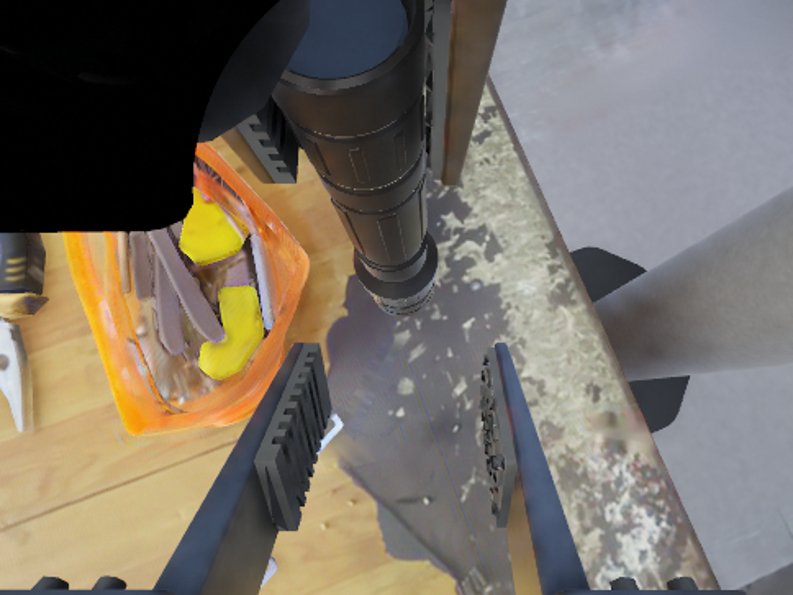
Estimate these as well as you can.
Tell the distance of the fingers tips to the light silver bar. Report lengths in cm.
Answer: Distance from the claw tips to the light silver bar is estimated at 19.0 cm.
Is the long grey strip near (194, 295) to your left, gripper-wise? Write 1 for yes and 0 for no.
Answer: 1
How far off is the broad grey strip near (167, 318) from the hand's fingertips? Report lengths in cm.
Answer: The distance separating the broad grey strip near (167, 318) from the fingertips is 21.6 cm.
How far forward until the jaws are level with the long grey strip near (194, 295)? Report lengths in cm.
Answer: Measured along the approach axis, the fingertips are short of the long grey strip near (194, 295) by 13.8 cm.
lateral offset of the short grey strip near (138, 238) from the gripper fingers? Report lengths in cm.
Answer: Relative to the jaws, the side-to-side position of the short grey strip near (138, 238) is 18.2 cm left.
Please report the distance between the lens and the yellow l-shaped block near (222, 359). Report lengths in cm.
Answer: The depth of the yellow l-shaped block near (222, 359) is 25.7 cm.
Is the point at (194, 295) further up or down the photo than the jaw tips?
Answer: In the photo, the point at (194, 295) appears further up.
